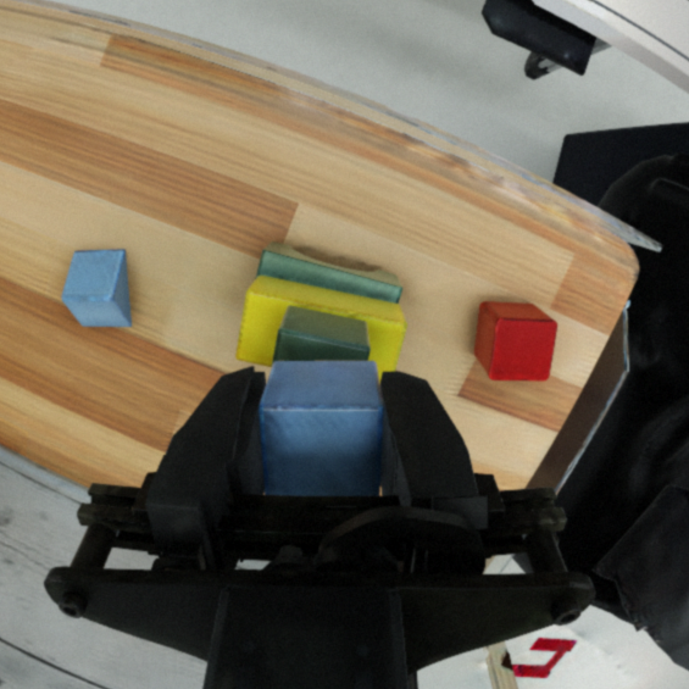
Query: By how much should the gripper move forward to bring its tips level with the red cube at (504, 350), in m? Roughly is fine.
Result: 0.08m
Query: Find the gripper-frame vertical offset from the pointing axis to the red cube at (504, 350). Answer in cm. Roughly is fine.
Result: down by 3cm
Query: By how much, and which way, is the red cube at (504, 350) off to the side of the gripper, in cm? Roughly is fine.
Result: right by 8cm
